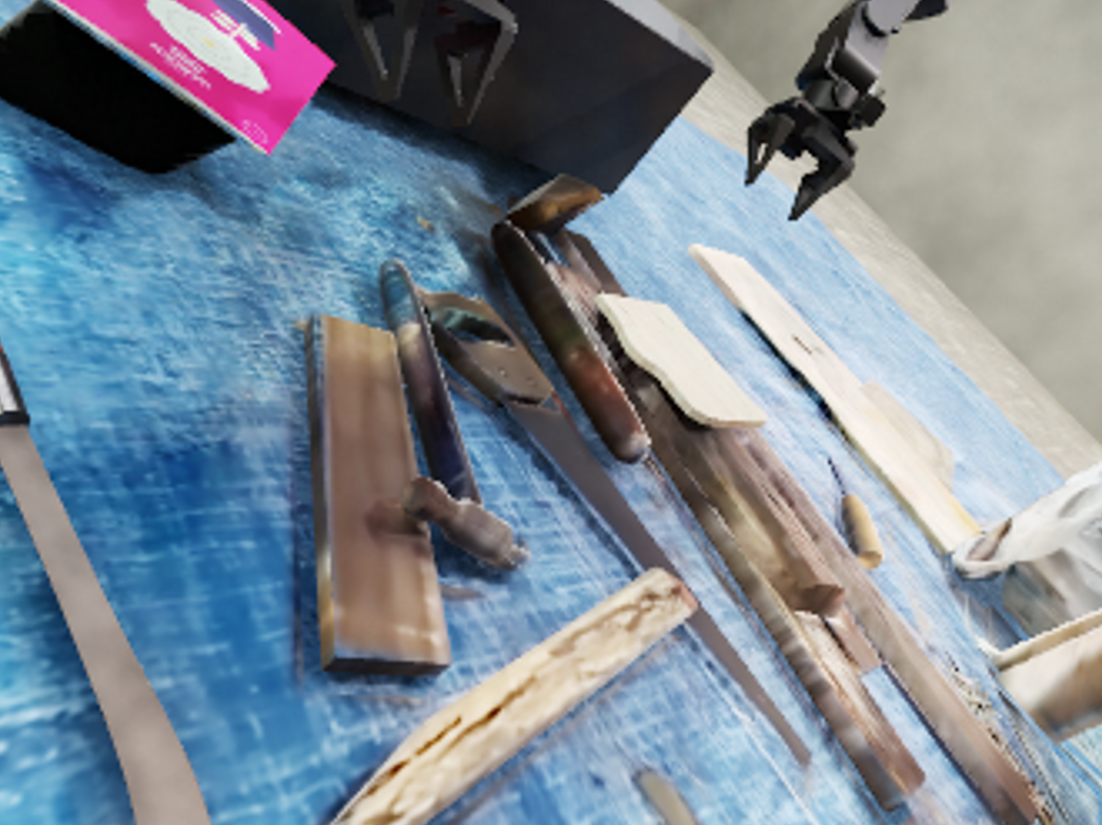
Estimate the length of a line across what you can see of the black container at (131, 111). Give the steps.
Actual size ≈ 6.8 cm
Edge pixels: (73, 137), (127, 60)
Size in the image = sqrt((127 - 73)^2 + (137 - 60)^2) = 94 px
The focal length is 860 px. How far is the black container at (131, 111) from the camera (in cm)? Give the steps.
Distance from the camera = focal length * actual size / size in the image = 860 * 6.8 / 94 = 62.2 cm
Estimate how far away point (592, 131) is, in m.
1.10
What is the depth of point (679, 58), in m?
1.06
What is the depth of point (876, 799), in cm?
67.3
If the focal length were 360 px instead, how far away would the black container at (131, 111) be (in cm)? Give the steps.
Distance from the camera = focal length * actual size / size in the image = 360 * 6.8 / 94 = 26.0 cm
